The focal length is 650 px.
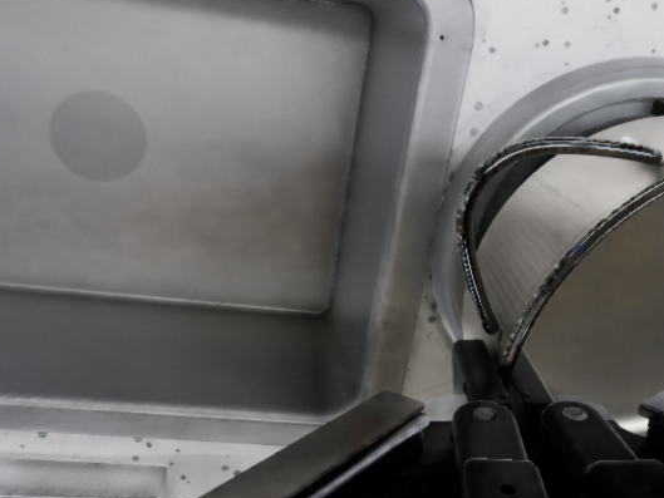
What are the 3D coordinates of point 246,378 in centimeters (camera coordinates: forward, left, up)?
(26.8, 3.4, -5.2)

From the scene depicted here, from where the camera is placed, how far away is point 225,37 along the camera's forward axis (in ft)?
0.857

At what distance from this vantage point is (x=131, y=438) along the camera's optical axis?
9.98 inches

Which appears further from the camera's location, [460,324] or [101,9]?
[101,9]

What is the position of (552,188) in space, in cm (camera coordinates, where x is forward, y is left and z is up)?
(16.5, -5.7, 1.6)

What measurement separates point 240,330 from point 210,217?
5.2 centimetres

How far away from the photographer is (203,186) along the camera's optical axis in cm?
28.5

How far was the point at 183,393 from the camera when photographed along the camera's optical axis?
0.841 ft

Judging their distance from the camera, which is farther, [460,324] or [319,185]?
[319,185]

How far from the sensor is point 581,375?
0.218m

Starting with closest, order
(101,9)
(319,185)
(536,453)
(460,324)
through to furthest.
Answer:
(536,453)
(460,324)
(101,9)
(319,185)

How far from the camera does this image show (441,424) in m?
0.130

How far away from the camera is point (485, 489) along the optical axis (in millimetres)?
93

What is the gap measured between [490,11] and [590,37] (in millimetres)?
35

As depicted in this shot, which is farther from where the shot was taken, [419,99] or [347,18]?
[347,18]

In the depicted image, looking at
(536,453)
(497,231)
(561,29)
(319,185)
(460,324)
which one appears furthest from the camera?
(319,185)

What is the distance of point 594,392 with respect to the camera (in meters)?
0.221

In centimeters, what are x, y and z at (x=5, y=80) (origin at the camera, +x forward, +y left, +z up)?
(26.5, 12.8, 6.6)

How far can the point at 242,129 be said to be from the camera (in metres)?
0.276

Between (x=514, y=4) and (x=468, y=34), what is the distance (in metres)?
0.017
